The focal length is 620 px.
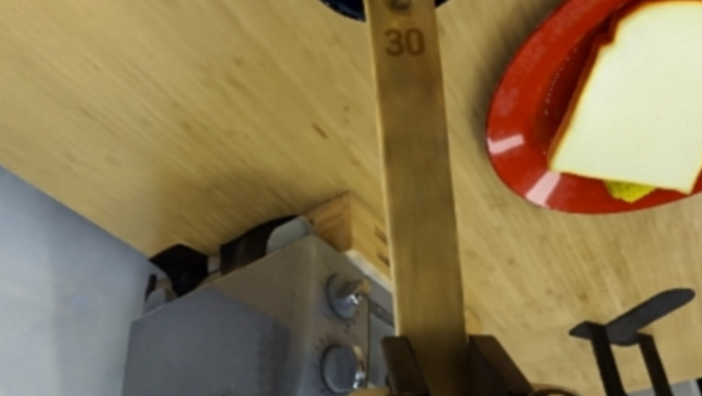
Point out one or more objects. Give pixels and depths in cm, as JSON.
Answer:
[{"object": "wooden slotted spatula", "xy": [418, 81], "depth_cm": 21.4}, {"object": "white bread slice", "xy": [632, 132], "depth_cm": 46.4}]

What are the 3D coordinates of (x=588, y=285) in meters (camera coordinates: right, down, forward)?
(0.273, 0.106, 0.716)

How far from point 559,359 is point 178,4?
706mm

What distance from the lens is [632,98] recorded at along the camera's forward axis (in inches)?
17.71

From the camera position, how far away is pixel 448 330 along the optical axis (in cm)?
17.1

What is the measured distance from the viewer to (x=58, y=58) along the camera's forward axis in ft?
1.449

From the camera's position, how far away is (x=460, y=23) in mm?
443

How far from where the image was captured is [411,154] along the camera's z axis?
200mm

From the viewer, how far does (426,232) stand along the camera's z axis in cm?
18.6

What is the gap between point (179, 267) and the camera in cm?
63.2

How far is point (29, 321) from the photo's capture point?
0.542 metres

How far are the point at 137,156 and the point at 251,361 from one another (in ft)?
0.644

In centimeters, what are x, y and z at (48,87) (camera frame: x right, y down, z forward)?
(-22.0, -7.6, 45.9)
